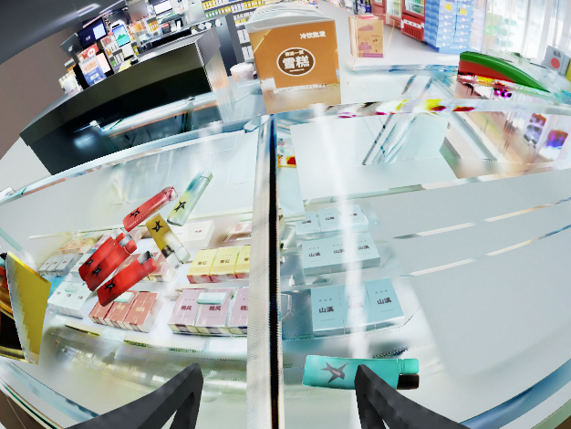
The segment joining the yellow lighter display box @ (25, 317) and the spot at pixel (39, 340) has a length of 34 mm.
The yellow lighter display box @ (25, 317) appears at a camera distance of 175 mm.
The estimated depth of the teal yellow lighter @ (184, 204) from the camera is 270 mm.
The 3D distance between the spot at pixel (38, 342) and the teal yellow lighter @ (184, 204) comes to 274 mm.
